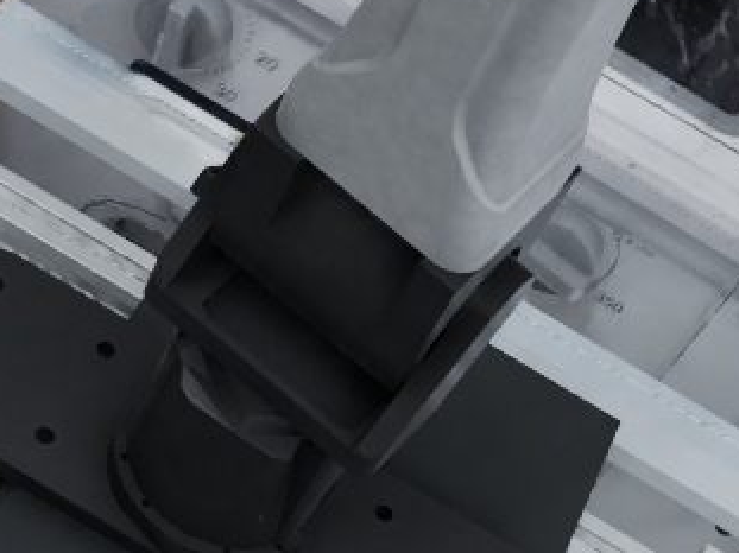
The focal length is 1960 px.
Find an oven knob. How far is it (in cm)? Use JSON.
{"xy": [193, 34], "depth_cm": 81.4}
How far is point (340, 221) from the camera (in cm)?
49.9
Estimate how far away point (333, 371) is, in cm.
54.3
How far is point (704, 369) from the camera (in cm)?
84.8
